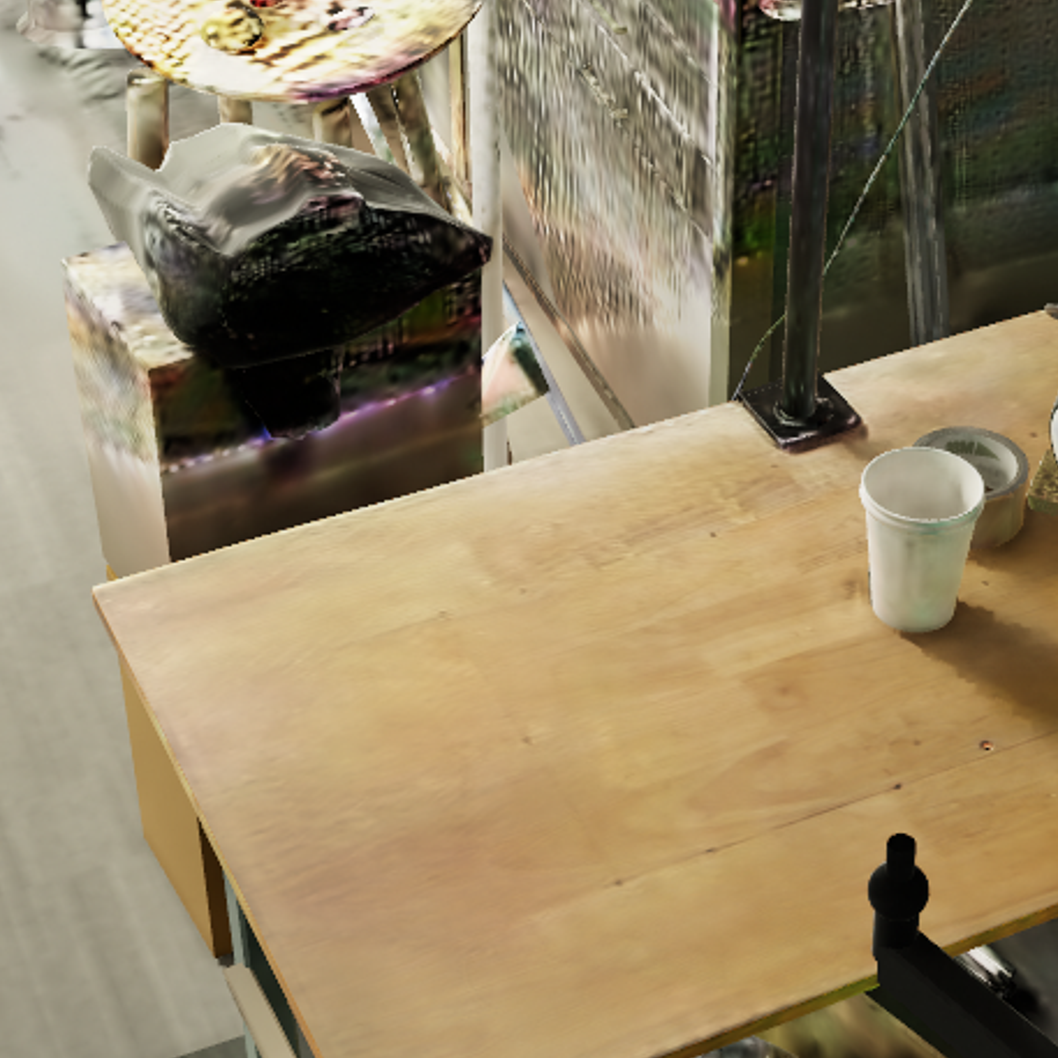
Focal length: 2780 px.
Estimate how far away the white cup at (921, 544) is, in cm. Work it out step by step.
Physical span ~ 13.7 cm
Edges: (921, 446), (921, 631)
Span in the image = 631 - 446 = 185 px
Depth = focal length * physical span / span in the image = 2780 * 13.7 / 185 = 205.9 cm
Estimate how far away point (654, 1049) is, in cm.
173.9
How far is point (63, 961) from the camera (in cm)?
293.7
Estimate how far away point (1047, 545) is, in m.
2.146
